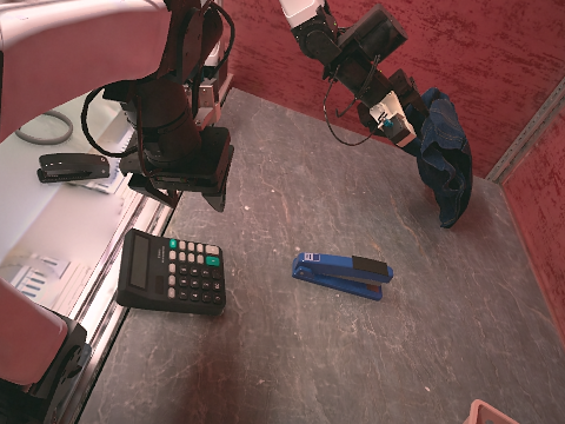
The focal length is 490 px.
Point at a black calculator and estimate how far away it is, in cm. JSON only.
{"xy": [201, 280], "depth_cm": 67.8}
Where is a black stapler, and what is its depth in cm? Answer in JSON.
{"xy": [85, 163], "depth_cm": 75.4}
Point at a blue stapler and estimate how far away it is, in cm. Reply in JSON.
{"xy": [326, 271], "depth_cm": 75.9}
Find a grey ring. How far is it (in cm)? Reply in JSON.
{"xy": [46, 140], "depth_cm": 79.7}
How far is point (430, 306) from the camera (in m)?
0.814
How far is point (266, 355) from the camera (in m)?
0.647
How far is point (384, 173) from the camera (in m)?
1.086
